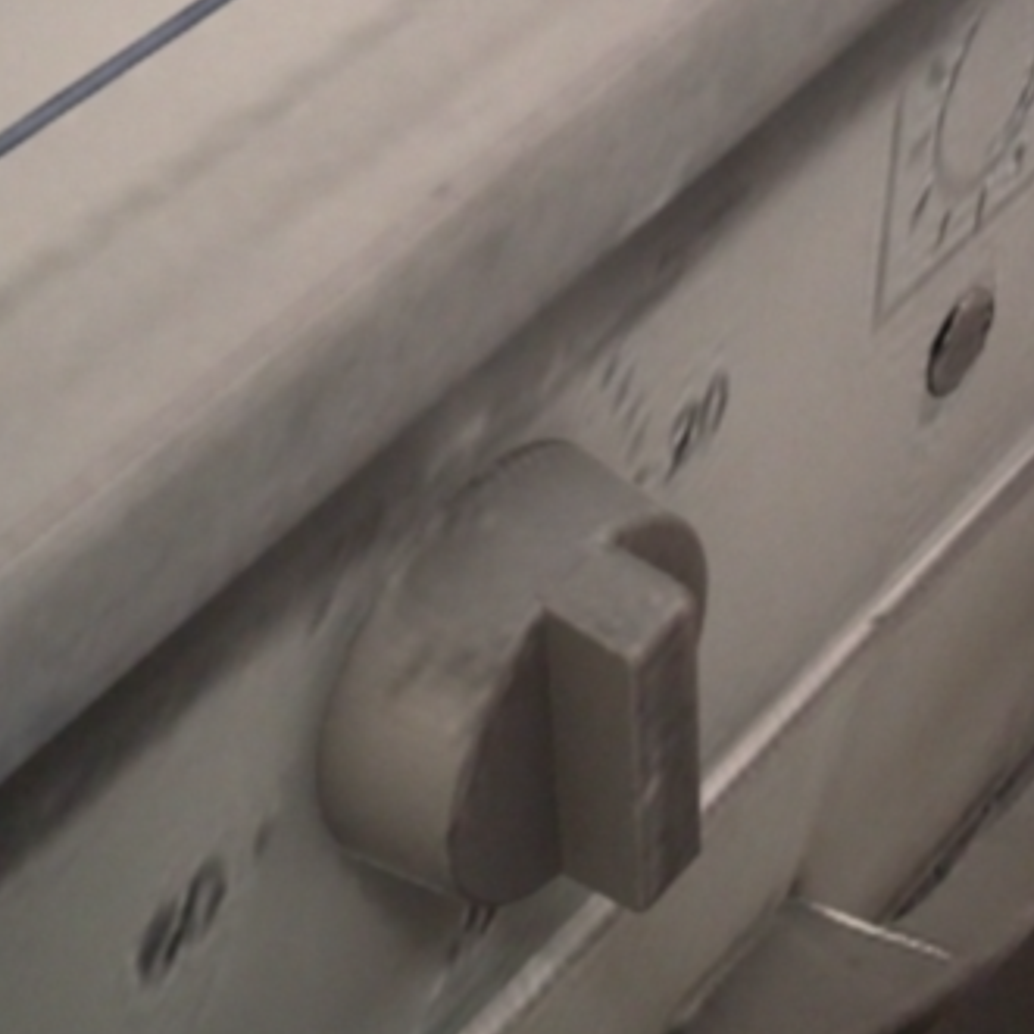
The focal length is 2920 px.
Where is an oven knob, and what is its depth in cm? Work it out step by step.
Location: (560, 648)
Edge pixels: (506, 905), (517, 447)
Apparent size = √((517 − 506)² + (905 − 447)²) = 458 px
Physical size ≈ 4.1 cm
Depth = focal length × physical size / apparent size = 2920 × 4.1 / 458 = 26.1 cm
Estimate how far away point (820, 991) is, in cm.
34.6
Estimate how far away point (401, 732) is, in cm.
24.2
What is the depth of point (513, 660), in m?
0.240
